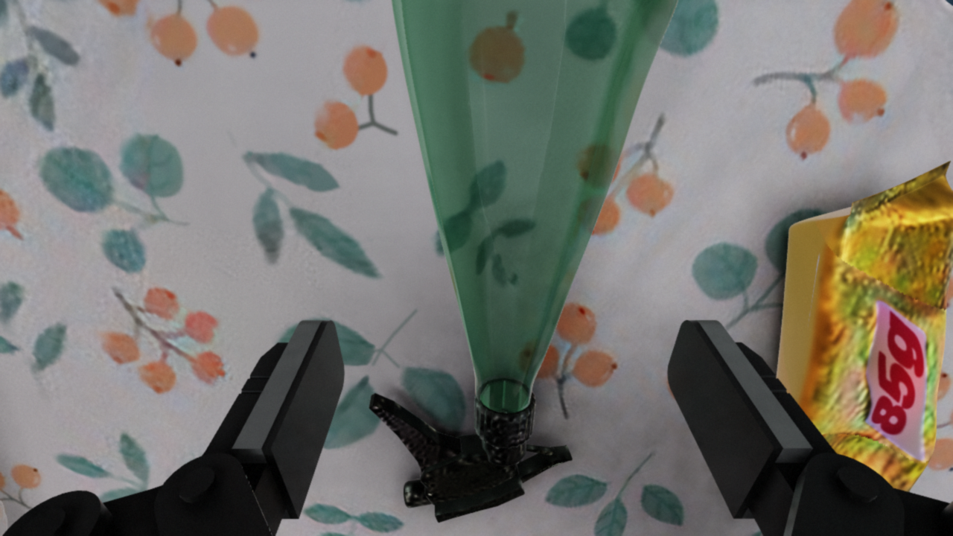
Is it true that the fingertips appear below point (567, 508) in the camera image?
No.

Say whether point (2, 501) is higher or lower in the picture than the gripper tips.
Lower.

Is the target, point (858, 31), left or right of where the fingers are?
Right.

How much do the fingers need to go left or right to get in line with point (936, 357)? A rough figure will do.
0.18 metres right.

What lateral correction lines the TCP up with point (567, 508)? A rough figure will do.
0.05 metres right.

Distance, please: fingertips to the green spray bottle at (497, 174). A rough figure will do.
0.05 metres.

